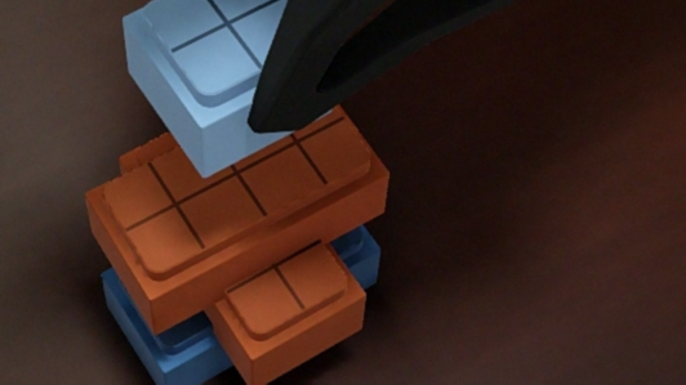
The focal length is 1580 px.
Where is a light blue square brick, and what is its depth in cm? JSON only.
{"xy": [183, 43], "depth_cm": 31.1}
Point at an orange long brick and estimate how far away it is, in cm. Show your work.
Position in the image: (250, 310)
Edges: (224, 349), (352, 275)
Size in the image = √((352 − 224)² + (349 − 275)²) = 148 px
Physical size ≈ 3.6 cm
Depth = focal length × physical size / size in the image = 1580 × 3.6 / 148 = 38.4 cm
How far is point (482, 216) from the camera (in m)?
0.424
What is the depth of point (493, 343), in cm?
40.4
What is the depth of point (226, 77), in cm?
30.7
